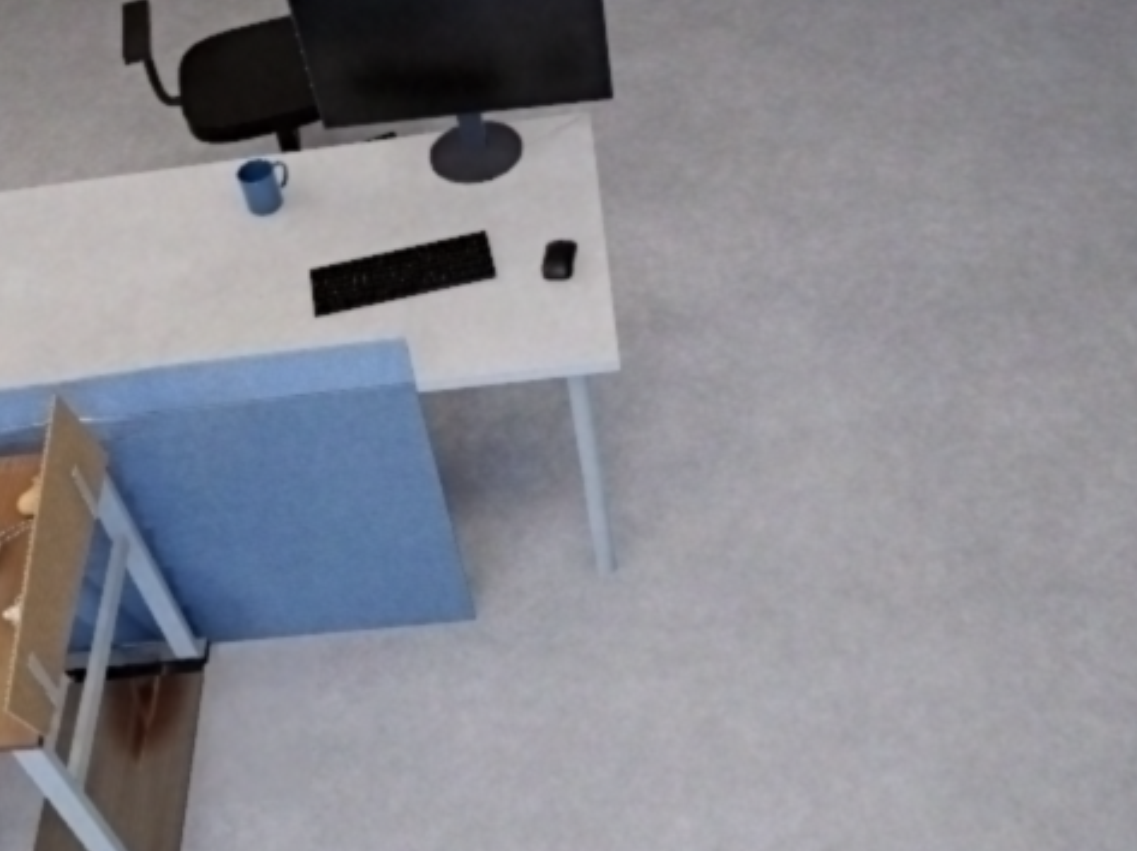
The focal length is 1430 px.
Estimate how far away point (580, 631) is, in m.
3.004
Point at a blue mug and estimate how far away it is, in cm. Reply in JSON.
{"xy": [256, 191], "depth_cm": 296.1}
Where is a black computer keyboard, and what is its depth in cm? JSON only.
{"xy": [457, 260], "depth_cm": 278.8}
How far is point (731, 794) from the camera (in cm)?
269.6
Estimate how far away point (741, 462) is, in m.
3.236
